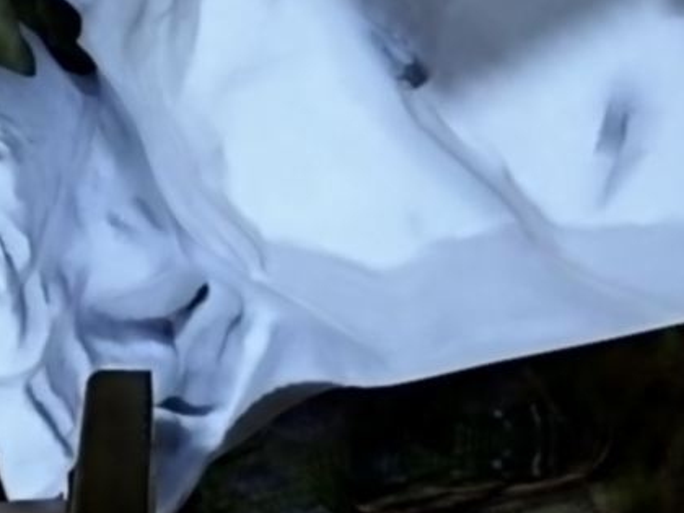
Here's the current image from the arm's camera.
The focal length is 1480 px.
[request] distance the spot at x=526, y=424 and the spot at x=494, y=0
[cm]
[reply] 22.6 centimeters
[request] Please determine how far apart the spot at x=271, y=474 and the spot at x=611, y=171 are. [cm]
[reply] 25.6 centimeters
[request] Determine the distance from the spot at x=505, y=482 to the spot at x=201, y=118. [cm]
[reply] 18.1 centimeters
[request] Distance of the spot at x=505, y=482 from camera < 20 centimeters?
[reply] No
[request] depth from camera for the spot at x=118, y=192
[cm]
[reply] 43.5 centimeters
